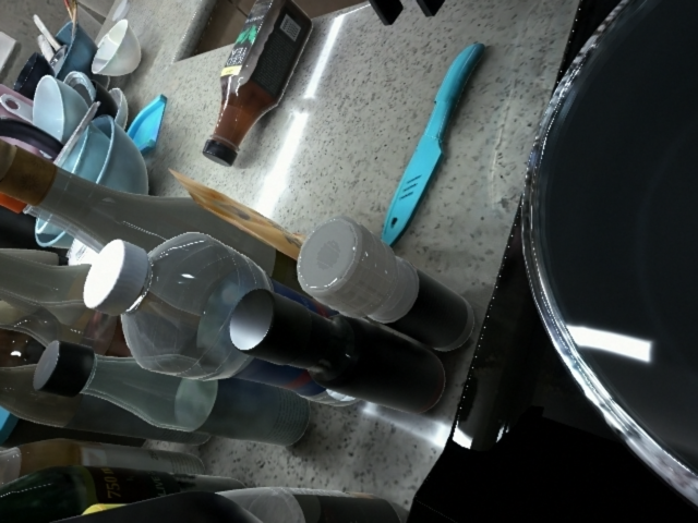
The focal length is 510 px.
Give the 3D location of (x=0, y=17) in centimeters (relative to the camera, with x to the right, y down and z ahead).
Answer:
(-86.1, -60.2, 126.5)

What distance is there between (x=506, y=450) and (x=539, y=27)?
341 millimetres

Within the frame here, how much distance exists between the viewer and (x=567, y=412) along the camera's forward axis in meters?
0.257

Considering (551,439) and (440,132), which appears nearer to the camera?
(551,439)

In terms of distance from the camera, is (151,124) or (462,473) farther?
(151,124)

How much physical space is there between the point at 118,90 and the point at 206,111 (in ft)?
1.093

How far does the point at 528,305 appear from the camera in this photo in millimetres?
280

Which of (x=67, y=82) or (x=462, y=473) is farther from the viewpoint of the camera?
(x=67, y=82)

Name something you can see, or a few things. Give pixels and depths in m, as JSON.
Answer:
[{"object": "bottle", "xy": [265, 53], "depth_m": 0.614}, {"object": "blue knife", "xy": [437, 117], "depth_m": 0.445}]

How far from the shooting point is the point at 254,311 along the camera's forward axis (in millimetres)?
261

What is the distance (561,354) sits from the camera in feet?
0.623

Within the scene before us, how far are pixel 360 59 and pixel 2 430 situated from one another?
50.9cm

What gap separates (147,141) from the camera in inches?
33.50

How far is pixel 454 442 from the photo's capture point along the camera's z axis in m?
0.277

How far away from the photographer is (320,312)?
0.360 meters

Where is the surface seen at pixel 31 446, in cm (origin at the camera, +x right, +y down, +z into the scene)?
(-24.1, 14.0, 38.8)

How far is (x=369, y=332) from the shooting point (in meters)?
0.302

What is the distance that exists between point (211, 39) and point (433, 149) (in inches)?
30.18
